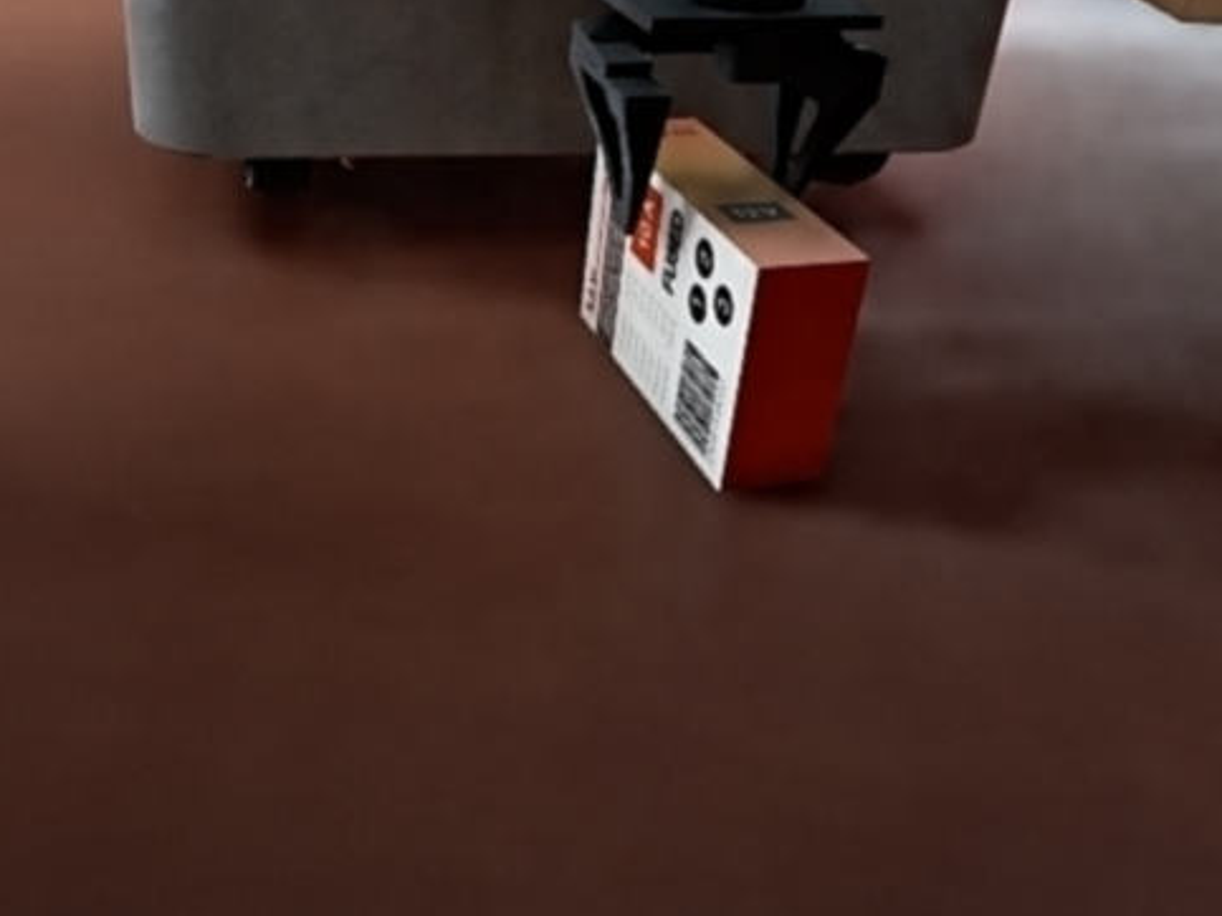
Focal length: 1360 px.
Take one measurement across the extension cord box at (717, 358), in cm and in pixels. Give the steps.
Actual size ≈ 15.1 cm
Edges: (705, 473), (739, 154)
Size in the image = √((739 - 705)² + (473 - 154)²) = 321 px
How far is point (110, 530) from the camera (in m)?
0.523
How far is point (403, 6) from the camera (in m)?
0.685
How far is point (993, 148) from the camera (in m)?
1.004
